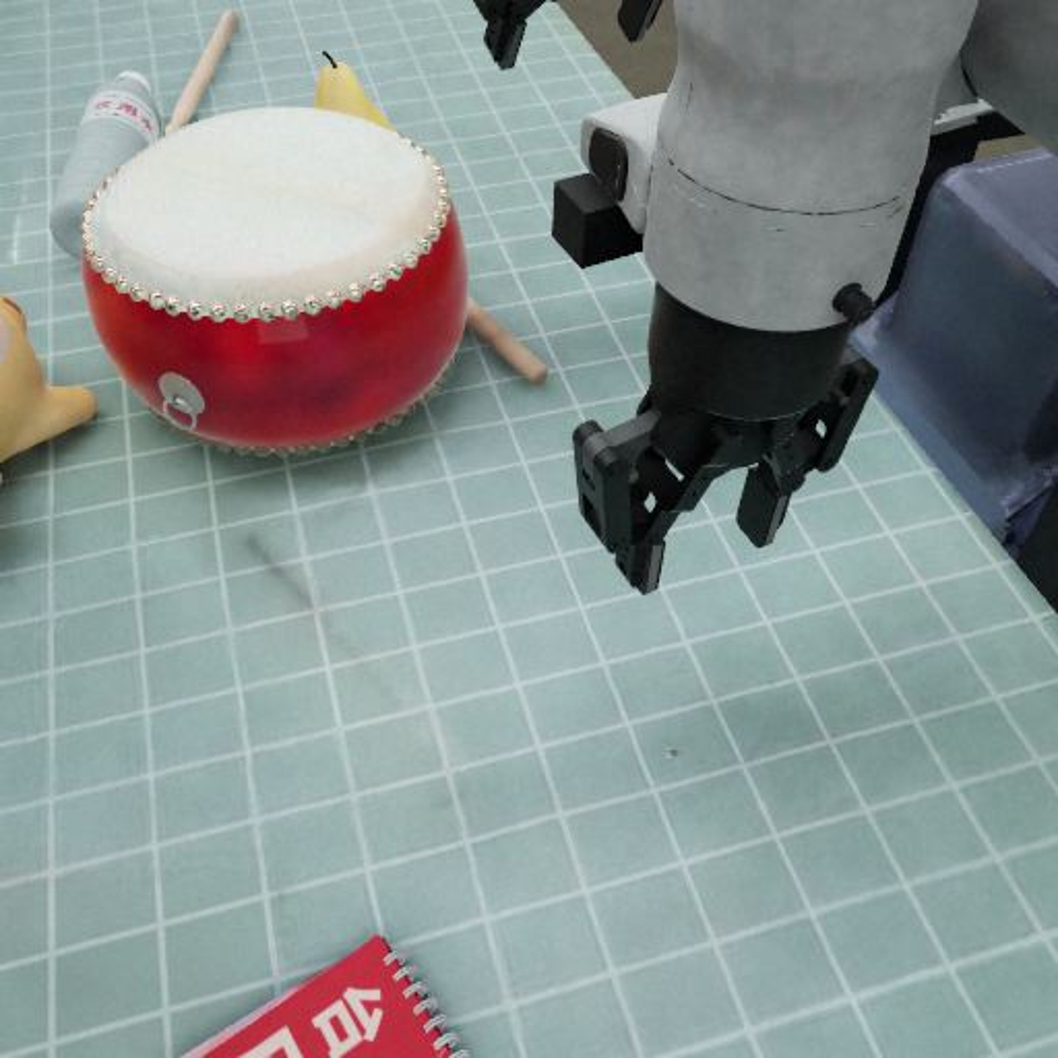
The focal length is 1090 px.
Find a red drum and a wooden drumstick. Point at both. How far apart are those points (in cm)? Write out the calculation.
Red drum: pixel (290, 249), depth ≈ 62.1 cm
Wooden drumstick: pixel (511, 354), depth ≈ 74.7 cm
Difference across the image ≈ 13.0 cm
Depth difference = 74.7 - 62.1 = 12.6 cm
Straight-line distance = √(difference across the image² + depth difference²) = √(13.0² + 12.6²) = 18.1 cm
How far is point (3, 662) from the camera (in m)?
0.60
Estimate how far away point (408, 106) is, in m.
0.99
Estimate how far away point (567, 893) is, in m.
0.51
